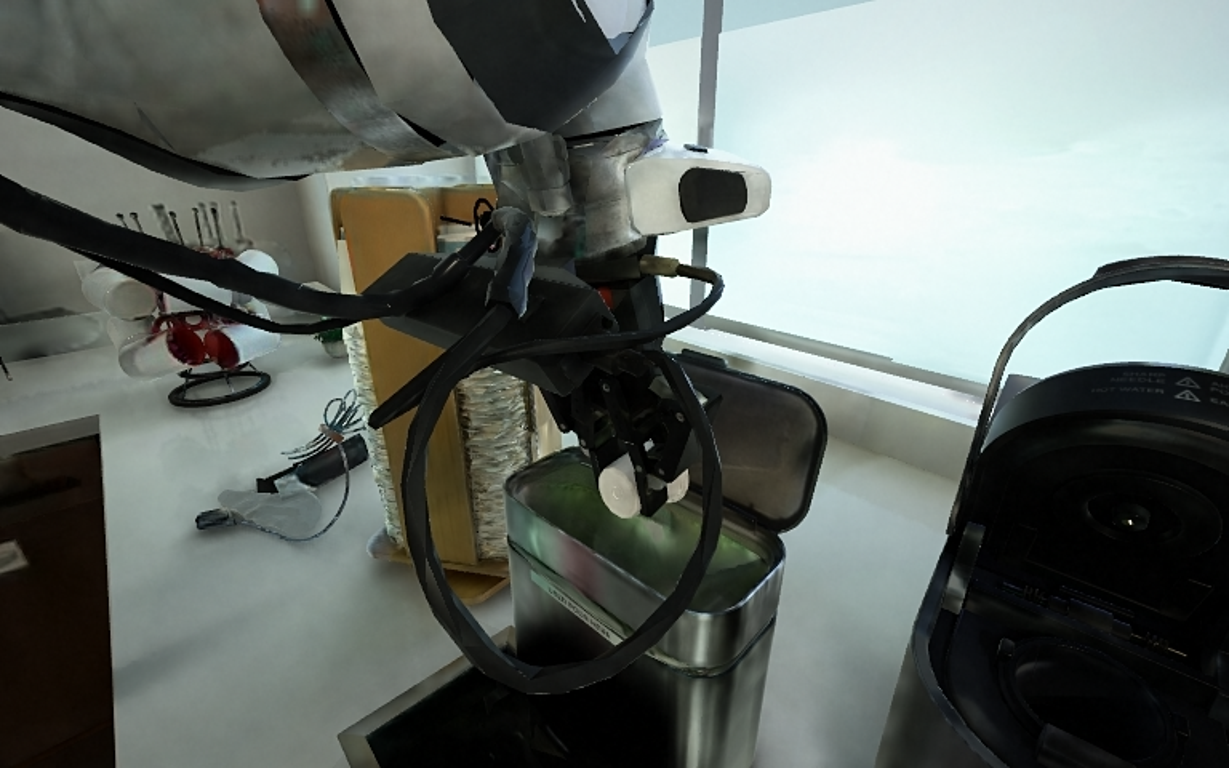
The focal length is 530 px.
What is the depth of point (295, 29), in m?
0.125
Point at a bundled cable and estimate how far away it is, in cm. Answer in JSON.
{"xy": [282, 508], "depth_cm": 79.7}
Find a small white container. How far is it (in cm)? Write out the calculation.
Position in the image: (623, 492)
Edges: (613, 462), (623, 518)
Apparent size = sqrt((623 - 613)^2 + (518 - 462)^2) = 57 px
Physical size ≈ 3.8 cm
Distance from the camera = focal length * physical size / apparent size = 530 * 3.8 / 57 = 35.3 cm
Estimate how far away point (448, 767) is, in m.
0.715
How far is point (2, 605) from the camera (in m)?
1.143
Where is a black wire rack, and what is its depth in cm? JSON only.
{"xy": [213, 375], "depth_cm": 120.2}
